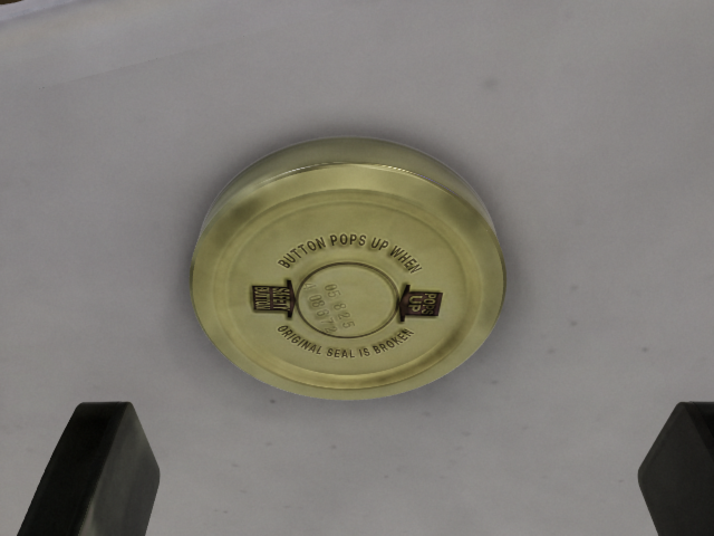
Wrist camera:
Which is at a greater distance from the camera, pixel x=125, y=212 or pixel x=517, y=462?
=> pixel x=517, y=462
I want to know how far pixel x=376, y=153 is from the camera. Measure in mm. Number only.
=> 101
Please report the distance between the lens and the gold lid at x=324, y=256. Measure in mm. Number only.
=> 112
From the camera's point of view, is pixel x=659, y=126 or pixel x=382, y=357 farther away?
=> pixel x=382, y=357
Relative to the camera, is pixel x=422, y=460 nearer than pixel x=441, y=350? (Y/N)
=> N
